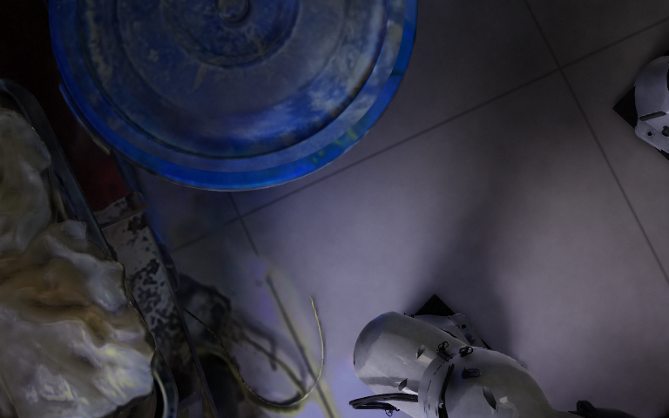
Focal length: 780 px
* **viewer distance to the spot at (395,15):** 92.1 cm
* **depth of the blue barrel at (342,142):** 91.3 cm
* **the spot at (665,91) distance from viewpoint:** 123.1 cm
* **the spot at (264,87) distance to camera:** 90.9 cm
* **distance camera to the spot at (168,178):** 91.8 cm
